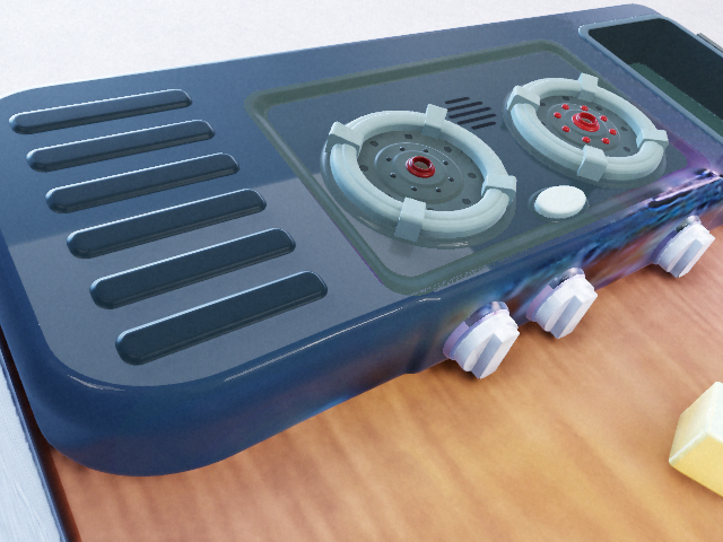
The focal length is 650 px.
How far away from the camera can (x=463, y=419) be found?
25.9 centimetres

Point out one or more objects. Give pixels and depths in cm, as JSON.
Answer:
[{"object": "dark blue toy stove", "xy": [244, 202], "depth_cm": 25.3}, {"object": "white stove button", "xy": [568, 204], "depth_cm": 29.3}, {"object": "stove knob", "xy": [576, 304], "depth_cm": 27.6}]

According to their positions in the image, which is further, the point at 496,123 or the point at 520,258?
the point at 496,123

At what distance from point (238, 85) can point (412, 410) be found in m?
0.170

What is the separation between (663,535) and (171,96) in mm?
269

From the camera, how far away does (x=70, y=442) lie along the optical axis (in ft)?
0.680

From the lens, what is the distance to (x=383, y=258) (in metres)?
0.253

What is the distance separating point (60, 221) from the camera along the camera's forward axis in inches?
9.09

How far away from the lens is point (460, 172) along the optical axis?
11.66 inches

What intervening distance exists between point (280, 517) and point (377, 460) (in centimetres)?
4.1

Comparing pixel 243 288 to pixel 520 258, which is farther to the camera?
pixel 520 258

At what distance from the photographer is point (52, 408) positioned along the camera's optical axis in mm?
196

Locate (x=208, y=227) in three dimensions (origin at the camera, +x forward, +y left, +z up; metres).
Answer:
(0.243, 0.057, 0.016)

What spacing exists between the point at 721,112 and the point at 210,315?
404 mm

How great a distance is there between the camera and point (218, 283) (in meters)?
0.226

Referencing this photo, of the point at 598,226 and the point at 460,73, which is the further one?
the point at 460,73

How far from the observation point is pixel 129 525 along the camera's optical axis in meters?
0.209

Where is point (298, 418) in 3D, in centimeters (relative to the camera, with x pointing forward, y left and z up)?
(23.9, 2.3, -5.4)
